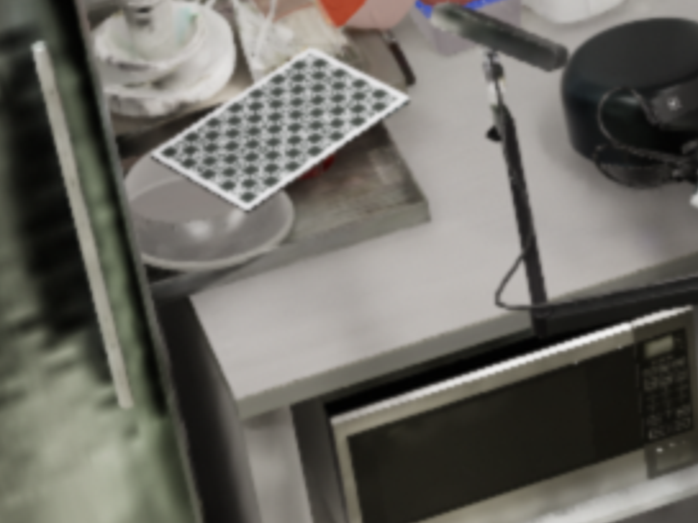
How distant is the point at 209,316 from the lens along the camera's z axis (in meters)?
3.879

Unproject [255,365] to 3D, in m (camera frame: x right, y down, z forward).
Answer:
(-0.120, 0.133, 3.795)

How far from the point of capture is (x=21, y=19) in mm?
3375

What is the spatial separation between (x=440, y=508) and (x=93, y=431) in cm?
54.7

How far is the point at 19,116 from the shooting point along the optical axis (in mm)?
3450

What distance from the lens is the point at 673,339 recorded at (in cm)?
400.8

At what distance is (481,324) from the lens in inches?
149.92

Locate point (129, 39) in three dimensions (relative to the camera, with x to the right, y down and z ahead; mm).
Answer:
(-314, -318, 4225)

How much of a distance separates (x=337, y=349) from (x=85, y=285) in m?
0.361

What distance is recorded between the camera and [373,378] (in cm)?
395.8

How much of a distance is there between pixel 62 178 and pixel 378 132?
71.6 centimetres

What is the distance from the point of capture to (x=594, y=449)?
13.395ft

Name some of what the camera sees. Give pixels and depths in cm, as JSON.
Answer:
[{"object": "checkerboard", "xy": [242, 155], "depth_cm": 396.4}]

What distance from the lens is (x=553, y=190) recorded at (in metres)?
3.985

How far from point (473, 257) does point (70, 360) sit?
0.568 meters
